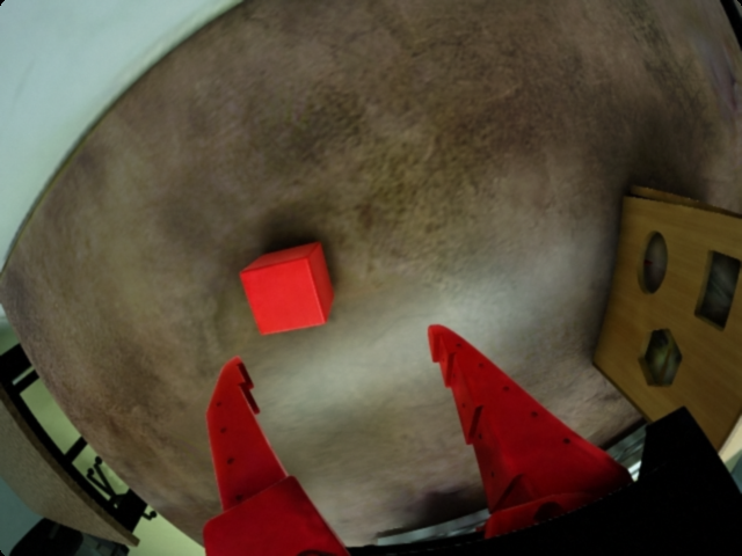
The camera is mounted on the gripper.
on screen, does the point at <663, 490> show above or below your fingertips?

below

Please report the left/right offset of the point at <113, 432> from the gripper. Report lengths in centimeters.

left 29.4 cm

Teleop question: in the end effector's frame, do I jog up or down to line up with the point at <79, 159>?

up

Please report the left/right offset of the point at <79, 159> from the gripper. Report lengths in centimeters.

left 22.6 cm

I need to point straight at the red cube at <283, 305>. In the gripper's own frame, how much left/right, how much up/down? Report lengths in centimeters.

left 4.3 cm, then down 2.0 cm

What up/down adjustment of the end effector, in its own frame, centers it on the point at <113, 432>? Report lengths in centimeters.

down 20.9 cm

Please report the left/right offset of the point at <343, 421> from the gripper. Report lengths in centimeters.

left 1.9 cm

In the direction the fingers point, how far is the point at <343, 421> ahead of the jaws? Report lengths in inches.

2.5 in

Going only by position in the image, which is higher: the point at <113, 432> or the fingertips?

the fingertips

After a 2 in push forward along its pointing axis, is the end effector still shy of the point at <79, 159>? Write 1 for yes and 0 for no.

1

